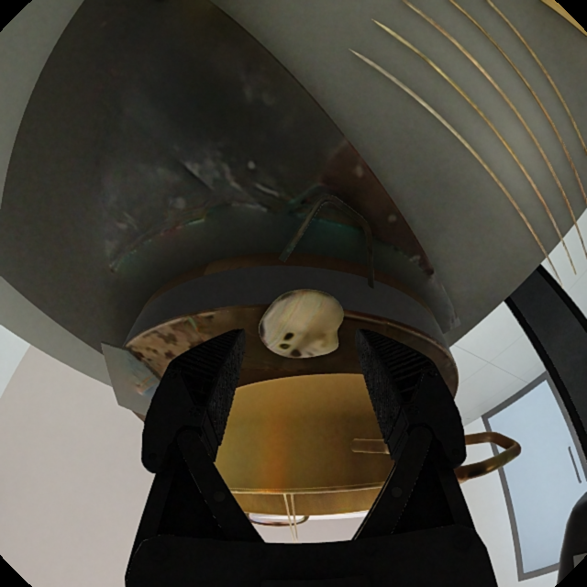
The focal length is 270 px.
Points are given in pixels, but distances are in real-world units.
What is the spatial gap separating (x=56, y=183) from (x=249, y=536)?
269mm

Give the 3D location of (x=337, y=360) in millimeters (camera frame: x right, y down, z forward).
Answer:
(33, 50, 195)

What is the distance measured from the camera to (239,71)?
121 millimetres

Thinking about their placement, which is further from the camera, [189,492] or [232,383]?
[232,383]

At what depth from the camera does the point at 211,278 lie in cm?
19.1

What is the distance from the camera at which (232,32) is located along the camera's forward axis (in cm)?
10.4

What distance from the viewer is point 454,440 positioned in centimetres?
7.3

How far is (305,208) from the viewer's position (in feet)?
0.60

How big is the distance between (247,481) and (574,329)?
2.183 ft

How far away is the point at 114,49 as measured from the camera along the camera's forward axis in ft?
0.32

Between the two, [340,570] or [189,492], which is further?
[189,492]

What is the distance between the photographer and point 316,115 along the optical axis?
141 mm

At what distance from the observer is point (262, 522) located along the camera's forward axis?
1.062ft

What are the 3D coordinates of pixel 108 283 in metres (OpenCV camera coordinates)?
(-0.184, -0.010, 0.226)

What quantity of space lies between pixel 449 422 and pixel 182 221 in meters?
0.20

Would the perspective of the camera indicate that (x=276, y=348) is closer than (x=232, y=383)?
No

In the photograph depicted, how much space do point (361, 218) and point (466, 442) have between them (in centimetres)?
19.3
